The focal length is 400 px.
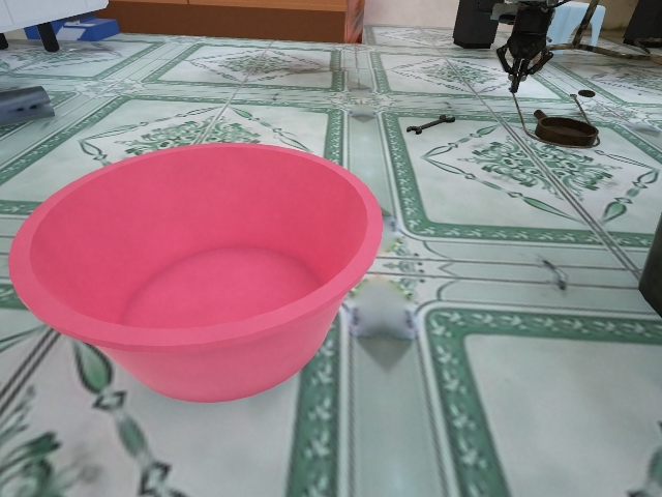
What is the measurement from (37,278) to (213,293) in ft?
0.546

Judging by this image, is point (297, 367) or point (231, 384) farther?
point (297, 367)

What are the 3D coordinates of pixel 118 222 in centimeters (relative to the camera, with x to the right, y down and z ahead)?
(-20.4, -2.5, 38.2)

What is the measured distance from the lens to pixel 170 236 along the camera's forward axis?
430mm

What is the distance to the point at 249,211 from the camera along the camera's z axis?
45.1 cm

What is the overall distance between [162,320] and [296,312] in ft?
0.646

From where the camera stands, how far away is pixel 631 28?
5.453ft

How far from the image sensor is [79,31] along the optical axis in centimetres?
133.8

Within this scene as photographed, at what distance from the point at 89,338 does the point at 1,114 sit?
733mm

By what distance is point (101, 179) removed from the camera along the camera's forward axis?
0.365 meters

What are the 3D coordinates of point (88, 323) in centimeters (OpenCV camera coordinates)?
(-13.7, 4.2, 22.4)

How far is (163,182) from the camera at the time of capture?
1.349ft

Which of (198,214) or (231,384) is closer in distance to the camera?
(231,384)

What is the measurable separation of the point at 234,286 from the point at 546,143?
0.669 metres

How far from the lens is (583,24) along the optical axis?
4.286ft

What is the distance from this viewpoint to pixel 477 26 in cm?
144.1

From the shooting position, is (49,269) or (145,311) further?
(145,311)
